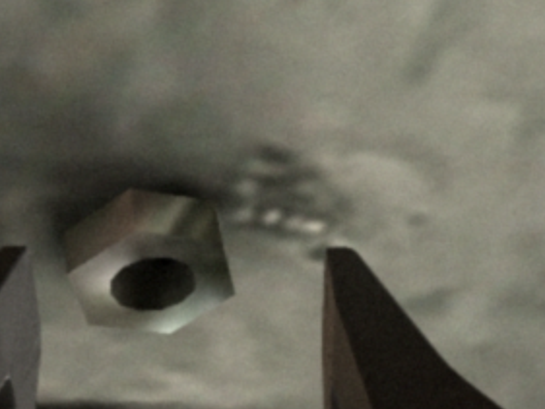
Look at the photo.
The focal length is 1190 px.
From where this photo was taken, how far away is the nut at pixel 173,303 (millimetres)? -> 138 millimetres
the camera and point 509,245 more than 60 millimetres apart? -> yes
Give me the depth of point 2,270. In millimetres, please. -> 117 millimetres
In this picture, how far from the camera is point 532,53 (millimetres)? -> 122 millimetres
